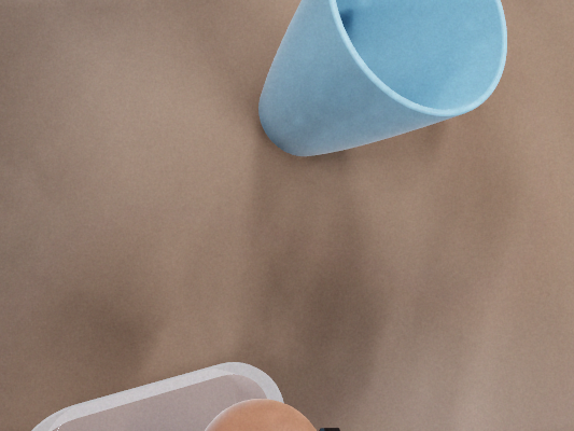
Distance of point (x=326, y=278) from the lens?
25.1 cm
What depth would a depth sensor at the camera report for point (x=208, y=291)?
22.4 cm
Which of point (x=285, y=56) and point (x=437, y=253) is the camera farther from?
point (x=437, y=253)
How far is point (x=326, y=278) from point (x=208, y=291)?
6.8 cm
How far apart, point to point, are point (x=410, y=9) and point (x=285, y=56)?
6.5 cm
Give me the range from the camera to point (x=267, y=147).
24.8 cm
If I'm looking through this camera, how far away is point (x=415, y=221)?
28.1 cm
